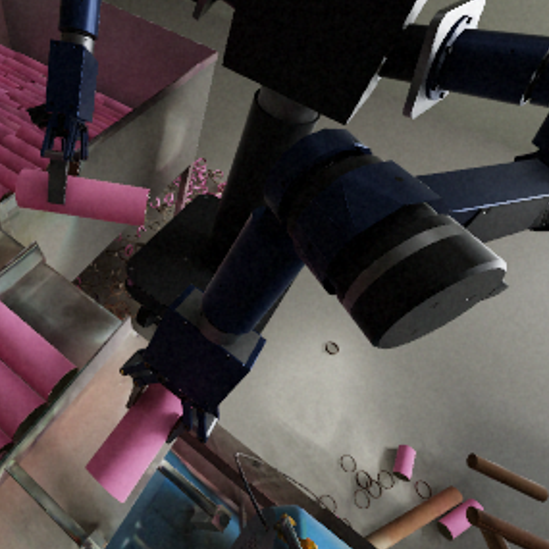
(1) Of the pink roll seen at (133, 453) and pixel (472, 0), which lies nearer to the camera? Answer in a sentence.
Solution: It looks like the pink roll seen at (133, 453) is nearer.
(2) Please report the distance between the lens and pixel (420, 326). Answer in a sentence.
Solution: I'd say 0.194 meters.
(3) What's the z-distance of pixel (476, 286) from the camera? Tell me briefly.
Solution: Close to 0.180 meters.
